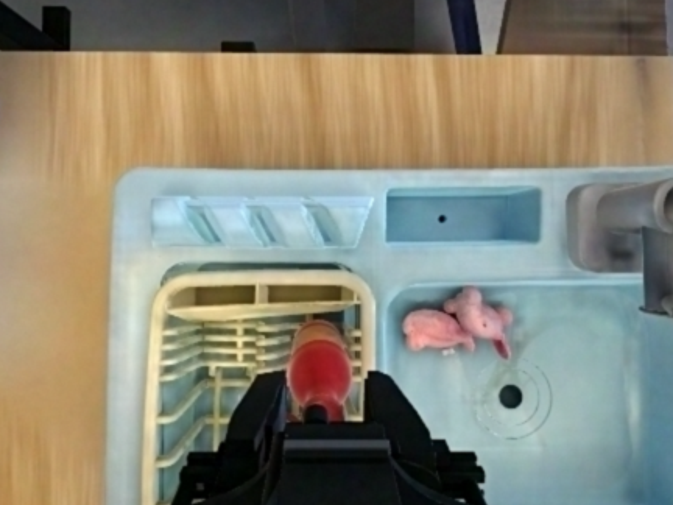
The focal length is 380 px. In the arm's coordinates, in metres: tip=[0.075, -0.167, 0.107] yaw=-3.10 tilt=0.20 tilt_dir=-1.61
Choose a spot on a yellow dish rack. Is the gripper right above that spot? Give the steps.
Yellow dish rack: at (242, 292)
Going straight down, the gripper lands at: (321, 345)
Offset right in the picture ~ -0.054 m
Offset up in the picture ~ 0.035 m
Picture right, in the arm's axes = (cos(yaw), sin(yaw)) = (cos(-3.10), sin(-3.10)) = (-0.999, -0.042)
Picture up, in the arm's axes = (-sin(yaw), cos(yaw)) = (0.042, -0.999)
Move = offset right * picture right + offset up * picture up = -0.054 * (-0.999, -0.042) + 0.035 * (0.042, -0.999) = (0.055, -0.033) m
Target = tip + move = (0.075, -0.167) + (0.055, -0.033) = (0.130, -0.200) m
Length of the move = sqrt(0.055**2 + (-0.033)**2) = 0.064 m
Lined up (within 0.02 m)? 0.064 >= 0.02, so no
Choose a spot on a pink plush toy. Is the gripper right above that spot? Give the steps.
Pink plush toy: at (418, 329)
Going straight down, the gripper lands at: (321, 345)
Offset right in the picture ~ 0.068 m
Offset up in the picture ~ 0.007 m
Picture right, in the arm's axes = (cos(yaw), sin(yaw)) = (cos(-3.10), sin(-3.10)) = (-0.999, -0.042)
Picture up, in the arm's axes = (-sin(yaw), cos(yaw)) = (0.042, -0.999)
Move = offset right * picture right + offset up * picture up = 0.068 * (-0.999, -0.042) + 0.007 * (0.042, -0.999) = (-0.068, -0.010) m
Target = tip + move = (0.075, -0.167) + (-0.068, -0.010) = (0.007, -0.177) m
Length of the move = sqrt((-0.068)**2 + (-0.010)**2) = 0.069 m
Lined up (within 0.02 m)? 0.069 >= 0.02, so no
